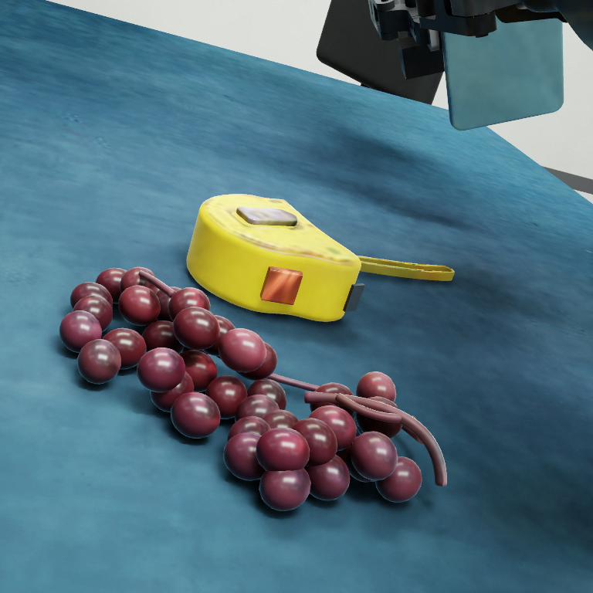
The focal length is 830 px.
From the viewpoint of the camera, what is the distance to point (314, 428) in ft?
0.870

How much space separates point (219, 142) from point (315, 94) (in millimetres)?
322

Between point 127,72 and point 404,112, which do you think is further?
point 404,112

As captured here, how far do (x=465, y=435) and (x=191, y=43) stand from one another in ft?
2.494

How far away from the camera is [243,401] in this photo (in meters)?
0.289

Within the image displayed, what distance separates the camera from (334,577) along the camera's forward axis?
0.796ft

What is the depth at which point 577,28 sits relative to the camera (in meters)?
0.304

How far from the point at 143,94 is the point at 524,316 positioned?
0.379 meters

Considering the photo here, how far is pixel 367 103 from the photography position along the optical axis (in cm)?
96.7

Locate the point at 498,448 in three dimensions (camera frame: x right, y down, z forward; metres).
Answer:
(0.082, 0.062, 0.338)

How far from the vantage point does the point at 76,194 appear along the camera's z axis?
45.0 centimetres

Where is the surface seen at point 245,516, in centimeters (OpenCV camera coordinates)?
(-1.6, 6.7, 25.5)

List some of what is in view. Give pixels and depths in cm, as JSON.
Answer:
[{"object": "yellow tape measure", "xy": [238, 228], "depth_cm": 38.0}]

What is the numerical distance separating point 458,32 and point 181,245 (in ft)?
0.581

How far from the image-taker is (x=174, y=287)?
326 mm

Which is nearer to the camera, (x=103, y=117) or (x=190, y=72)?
(x=103, y=117)

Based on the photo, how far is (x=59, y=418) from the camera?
0.272 metres

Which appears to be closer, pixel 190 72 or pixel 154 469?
pixel 154 469
